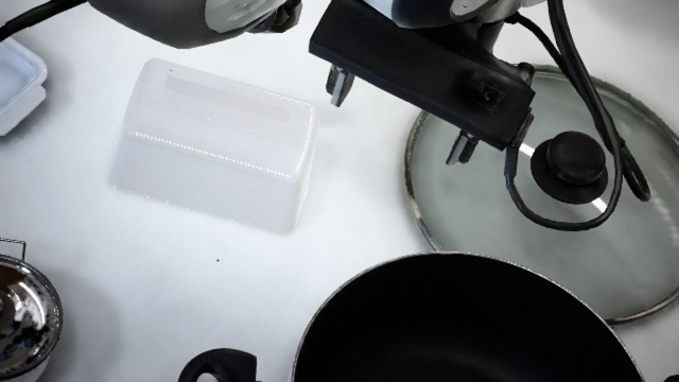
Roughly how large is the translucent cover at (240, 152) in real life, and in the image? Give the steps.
Actual size ≈ 13.9 cm
Endpoints: (123, 120), (310, 172)
Size in the image = √((310 - 123)² + (172 - 120)²) = 194 px
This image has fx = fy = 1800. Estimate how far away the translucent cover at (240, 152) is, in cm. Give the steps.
Depth = focal length · actual size / size in the image = 1800 · 13.9 / 194 = 129.0 cm
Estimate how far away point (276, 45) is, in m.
1.432
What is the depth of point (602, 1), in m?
1.533
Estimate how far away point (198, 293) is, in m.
1.284
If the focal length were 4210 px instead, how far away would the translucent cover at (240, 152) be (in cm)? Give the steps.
Depth = focal length · actual size / size in the image = 4210 · 13.9 / 194 = 301.6 cm
